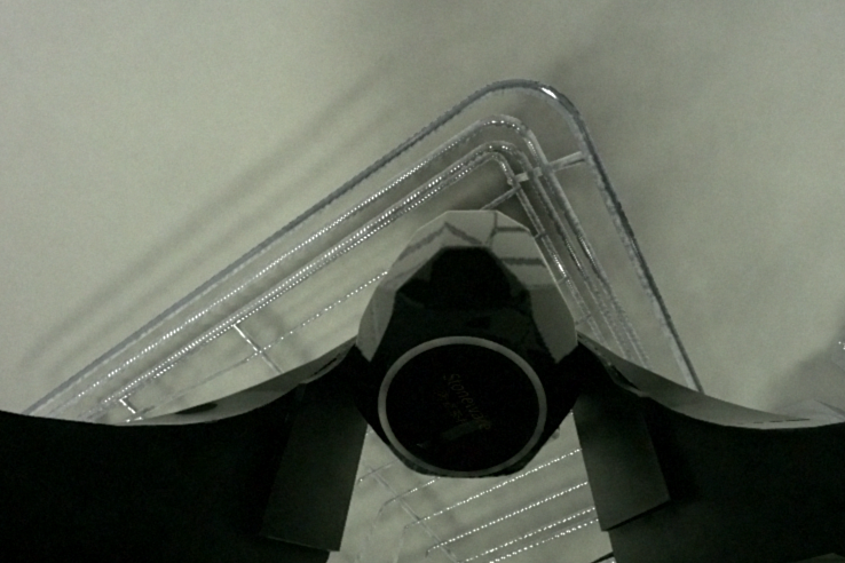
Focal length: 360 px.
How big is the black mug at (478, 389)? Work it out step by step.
Physical span ≈ 9.1 cm
Endpoints: (406, 244), (519, 470)
Span in the image = √((519 − 406)² + (470 − 244)²) = 253 px
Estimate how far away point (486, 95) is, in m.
0.098
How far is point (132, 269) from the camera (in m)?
0.242
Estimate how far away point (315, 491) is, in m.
0.095
